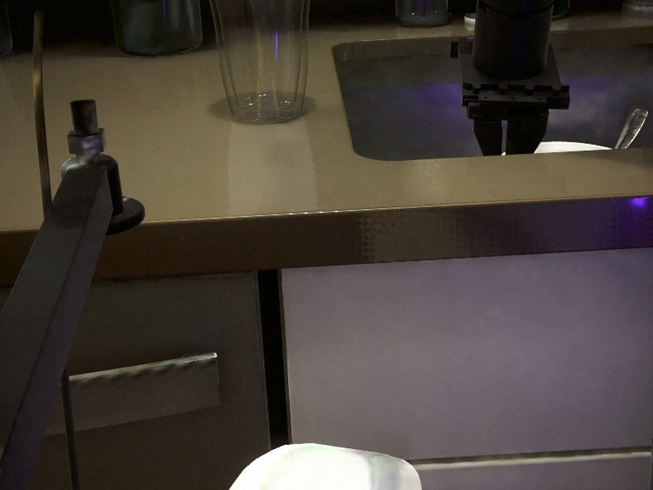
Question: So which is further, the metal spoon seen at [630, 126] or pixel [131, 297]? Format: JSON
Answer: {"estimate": "metal spoon seen at [630, 126]"}

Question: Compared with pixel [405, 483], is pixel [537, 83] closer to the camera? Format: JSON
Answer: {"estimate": false}

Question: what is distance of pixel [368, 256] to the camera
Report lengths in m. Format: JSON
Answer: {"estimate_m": 0.77}

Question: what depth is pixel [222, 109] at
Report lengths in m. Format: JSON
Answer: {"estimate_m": 0.99}

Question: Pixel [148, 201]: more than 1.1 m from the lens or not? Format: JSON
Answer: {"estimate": false}

